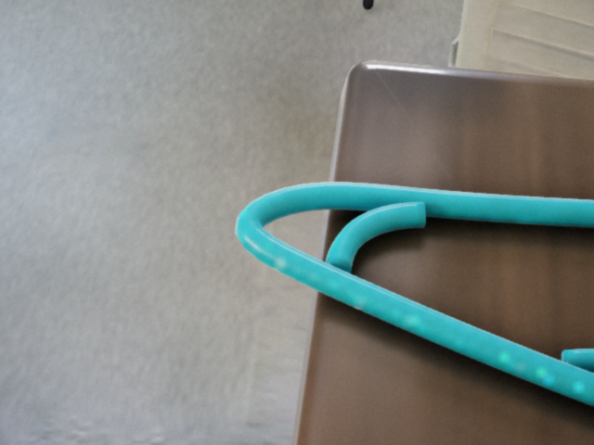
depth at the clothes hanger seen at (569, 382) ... 14 inches.
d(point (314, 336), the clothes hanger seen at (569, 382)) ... 3 inches.
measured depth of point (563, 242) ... 16 inches.
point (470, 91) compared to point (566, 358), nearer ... Point (566, 358).
